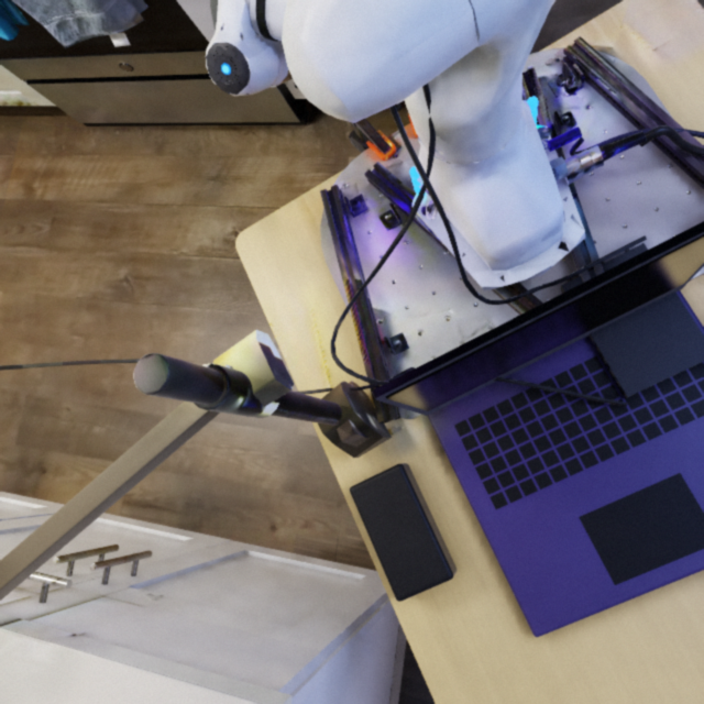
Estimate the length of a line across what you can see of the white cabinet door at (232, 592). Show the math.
Real span: about 44.1 cm
Endpoints: (91, 563), (365, 620)
Apparent span = sqrt((365 - 91)^2 + (620 - 563)^2) = 280 px
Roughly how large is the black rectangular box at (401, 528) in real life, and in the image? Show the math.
Real span: about 14.4 cm
Endpoints: (378, 474), (428, 589)
Apparent span = sqrt((428 - 378)^2 + (589 - 474)^2) = 125 px
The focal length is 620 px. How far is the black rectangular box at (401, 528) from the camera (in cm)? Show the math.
Depth = focal length * real span / apparent span = 620 * 14.4 / 125 = 71.4 cm
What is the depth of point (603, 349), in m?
0.723
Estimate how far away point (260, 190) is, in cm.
177.6
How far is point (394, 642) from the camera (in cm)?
133.0
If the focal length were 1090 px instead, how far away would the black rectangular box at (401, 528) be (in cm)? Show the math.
Depth = focal length * real span / apparent span = 1090 * 14.4 / 125 = 125.6 cm
